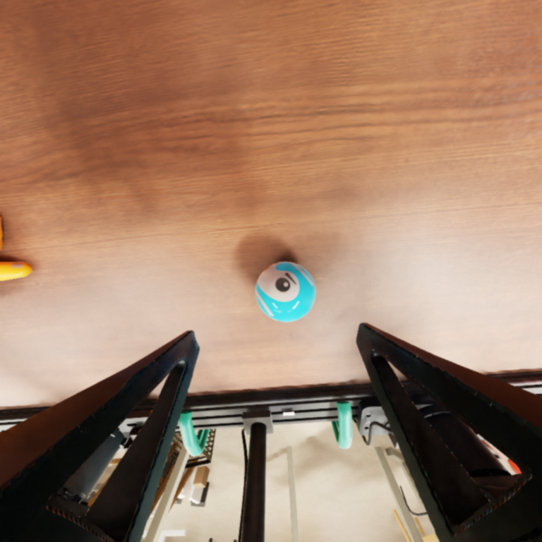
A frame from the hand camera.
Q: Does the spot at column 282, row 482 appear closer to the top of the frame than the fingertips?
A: No.
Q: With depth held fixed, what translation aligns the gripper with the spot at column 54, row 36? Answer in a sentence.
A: In the plane perpendicular to the gripper's axis, the tool must move to align with the spot at column 54, row 36 by 16.4 centimetres to the left and 18.2 centimetres up.
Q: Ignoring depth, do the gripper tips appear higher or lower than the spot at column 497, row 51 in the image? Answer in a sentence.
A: The gripper tips are lower in the image.
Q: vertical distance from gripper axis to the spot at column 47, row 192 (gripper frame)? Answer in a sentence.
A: Measured in the wrist cam image, the spot at column 47, row 192's vertical distance from the end effector's aim line is 7.6 centimetres up.
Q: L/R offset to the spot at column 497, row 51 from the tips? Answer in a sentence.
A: Relative to the jaws, the side-to-side position of the spot at column 497, row 51 is 16.9 centimetres to the right.
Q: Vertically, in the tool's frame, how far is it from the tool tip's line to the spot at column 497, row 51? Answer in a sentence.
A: On the wrist cam picture, the spot at column 497, row 51 is away from where the fingers aim, vertically, by 17.2 centimetres up.
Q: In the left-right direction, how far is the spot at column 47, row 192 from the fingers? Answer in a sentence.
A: Measured sideways from the fingers, the position of the spot at column 47, row 192 is 22.1 centimetres to the left.
